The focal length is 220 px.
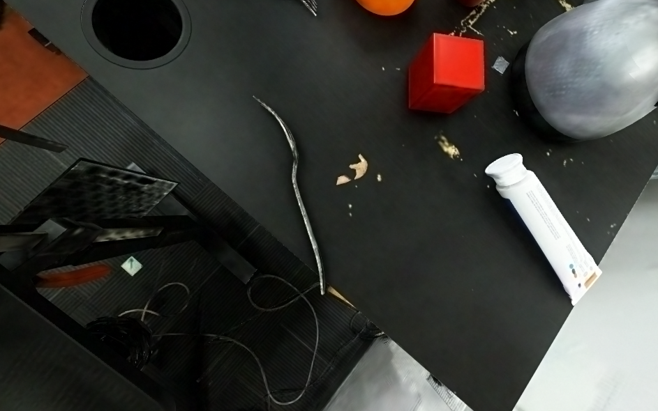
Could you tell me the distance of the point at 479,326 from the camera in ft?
0.738

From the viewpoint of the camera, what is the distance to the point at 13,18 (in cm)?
85.4

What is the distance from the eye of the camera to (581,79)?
0.190 meters

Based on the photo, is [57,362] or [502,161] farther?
[502,161]

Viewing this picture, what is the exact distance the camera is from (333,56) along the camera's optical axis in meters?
0.220

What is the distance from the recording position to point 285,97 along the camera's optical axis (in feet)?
0.695

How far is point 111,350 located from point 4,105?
4.257ft

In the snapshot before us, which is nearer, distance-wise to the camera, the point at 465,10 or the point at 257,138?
the point at 257,138

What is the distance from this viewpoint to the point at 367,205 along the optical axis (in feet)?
0.711

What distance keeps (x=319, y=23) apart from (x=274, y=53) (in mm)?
58

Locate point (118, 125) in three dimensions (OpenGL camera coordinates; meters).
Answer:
(-0.821, 0.316, -0.882)

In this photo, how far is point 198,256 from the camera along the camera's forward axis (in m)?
0.894

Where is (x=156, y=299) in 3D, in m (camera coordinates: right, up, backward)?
(-0.657, -0.359, -0.868)

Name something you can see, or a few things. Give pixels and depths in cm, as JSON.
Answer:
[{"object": "red cube block", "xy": [439, 70], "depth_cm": 18.3}, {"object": "thin grey rod", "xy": [322, 277], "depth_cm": 19.6}, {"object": "white tube", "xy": [519, 195], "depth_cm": 20.9}]

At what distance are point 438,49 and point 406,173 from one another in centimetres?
11.0

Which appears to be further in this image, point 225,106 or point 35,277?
point 35,277

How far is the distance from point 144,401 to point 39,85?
1.311 m

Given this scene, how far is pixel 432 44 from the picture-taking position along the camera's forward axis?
18.5 cm
